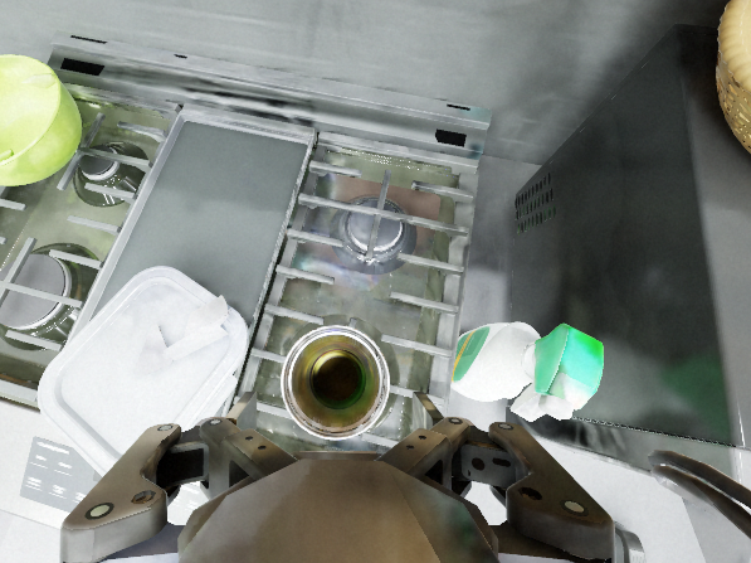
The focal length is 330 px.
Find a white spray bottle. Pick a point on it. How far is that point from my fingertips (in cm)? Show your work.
Where the fingertips would meet: pixel (334, 403), depth ≈ 19.8 cm
White spray bottle: pixel (474, 370), depth ≈ 38.0 cm
Forward = object depth - fingertip depth = 38.0 - 19.8 = 18.2 cm
Right of the fingertips ≈ 16.1 cm
Down from the fingertips ≈ 3.8 cm
Distance = sqrt(forward^2 + right^2 + down^2) = sqrt(18.2^2 + 16.1^2 + 3.8^2) = 24.6 cm
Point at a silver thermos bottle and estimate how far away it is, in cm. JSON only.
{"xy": [337, 398], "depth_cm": 39.3}
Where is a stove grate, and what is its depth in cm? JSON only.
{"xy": [447, 318], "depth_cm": 45.0}
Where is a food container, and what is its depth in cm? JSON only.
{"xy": [155, 359], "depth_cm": 36.9}
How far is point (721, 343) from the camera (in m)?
0.211
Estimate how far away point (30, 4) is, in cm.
54.9
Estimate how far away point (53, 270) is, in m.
0.503
